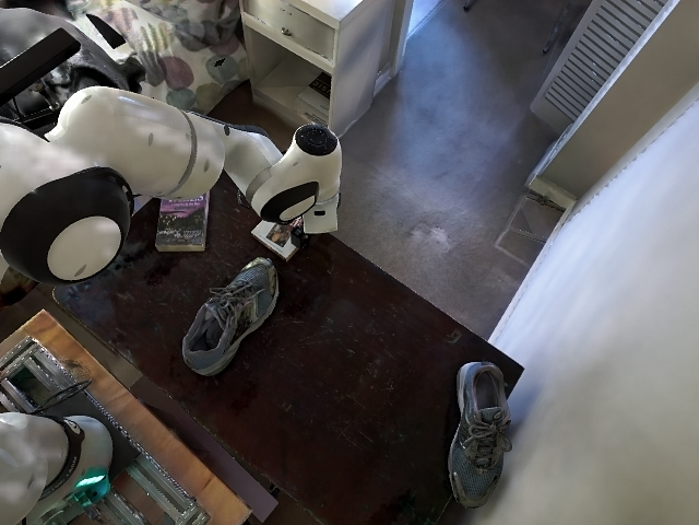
The camera is separated from the surface at <490, 220> by 2.04 meters.
The surface at <470, 72> and the surface at <440, 348> differ in depth, and the closer of them is the surface at <440, 348>.
Measured from the camera, the farther of the surface at <627, 408> and the surface at <316, 374> is the surface at <316, 374>.
Given the surface at <296, 33> and the surface at <343, 500>, the farther one from the lens is the surface at <296, 33>.
